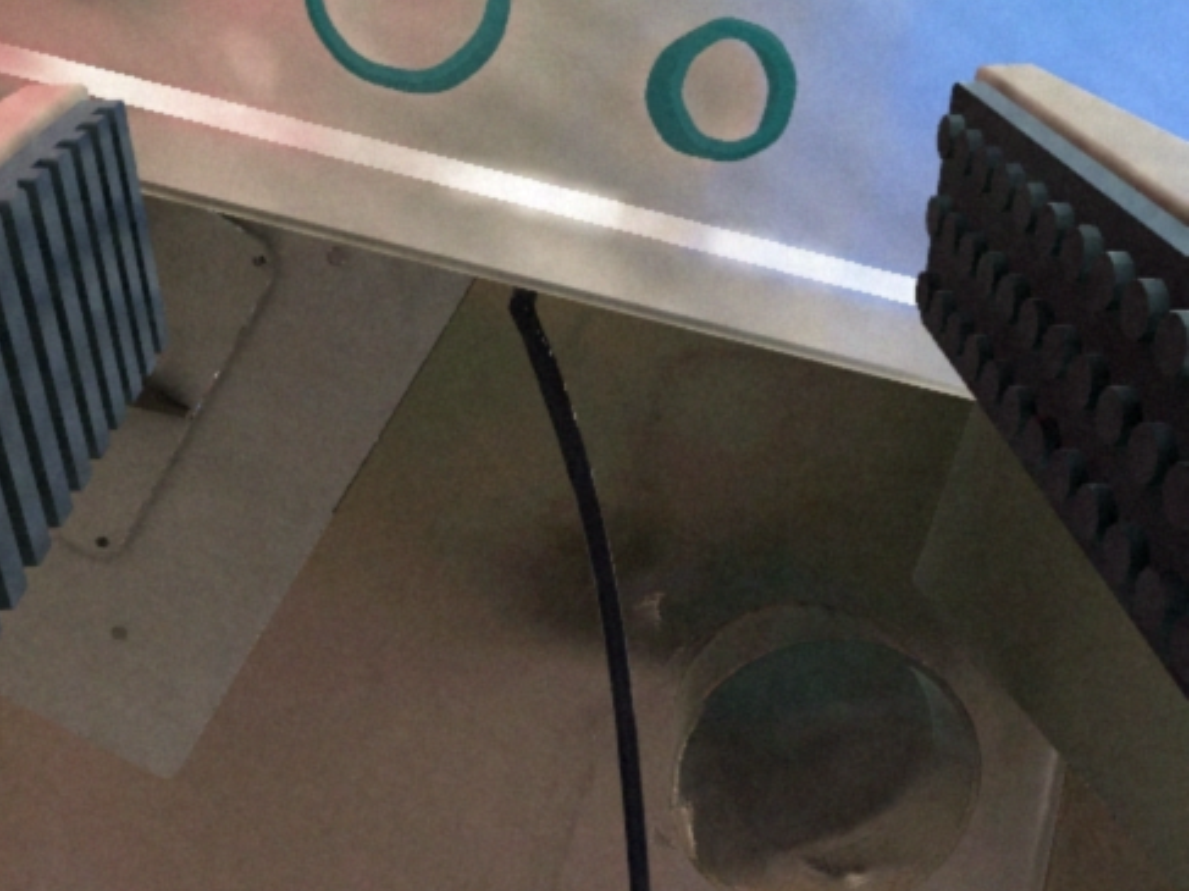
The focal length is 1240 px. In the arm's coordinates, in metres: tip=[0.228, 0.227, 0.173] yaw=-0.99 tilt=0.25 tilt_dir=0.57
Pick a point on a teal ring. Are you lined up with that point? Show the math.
Teal ring: at (477, 47)
Going straight down, the gripper lands at: (528, 151)
Gap right in the image ≈ -0.009 m
Gap up in the image ≈ 0.018 m
Image right, in the arm's axes = (cos(yaw), sin(yaw)) = (cos(-0.99), sin(-0.99)) = (0.549, -0.836)
Image up, in the arm's axes = (-sin(yaw), cos(yaw)) = (0.836, 0.549)
Move = gap right × image right + gap up × image up = -0.009 × (0.549, -0.836) + 0.018 × (0.836, 0.549) = (0.010, 0.017) m
New position = tip + move = (0.228, 0.227) + (0.010, 0.017) = (0.238, 0.244) m
Distance to move = √(0.010² + 0.017²) = 0.01972 m
Lined up (within 0.02 m)? 0.01972 < 0.02, so yes
